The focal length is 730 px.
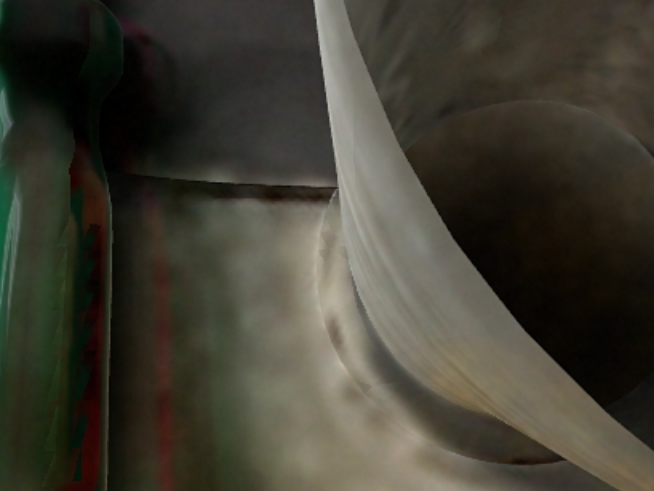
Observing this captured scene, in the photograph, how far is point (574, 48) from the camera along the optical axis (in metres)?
0.105

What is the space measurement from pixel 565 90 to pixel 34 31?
8.6 cm

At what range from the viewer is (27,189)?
114 millimetres

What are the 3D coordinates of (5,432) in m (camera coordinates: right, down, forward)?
(-0.044, 0.026, 0.105)

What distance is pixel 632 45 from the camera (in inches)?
3.94

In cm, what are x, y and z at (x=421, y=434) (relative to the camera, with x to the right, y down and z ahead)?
(1.6, 3.2, 12.5)

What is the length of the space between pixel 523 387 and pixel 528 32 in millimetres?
87

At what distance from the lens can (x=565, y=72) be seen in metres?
0.113

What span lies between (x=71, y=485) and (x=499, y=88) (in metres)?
0.089

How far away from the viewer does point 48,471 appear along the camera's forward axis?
106mm

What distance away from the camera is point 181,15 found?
5.42 inches

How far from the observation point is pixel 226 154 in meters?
0.133

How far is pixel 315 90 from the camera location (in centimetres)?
13.4

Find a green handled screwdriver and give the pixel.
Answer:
[8,376]
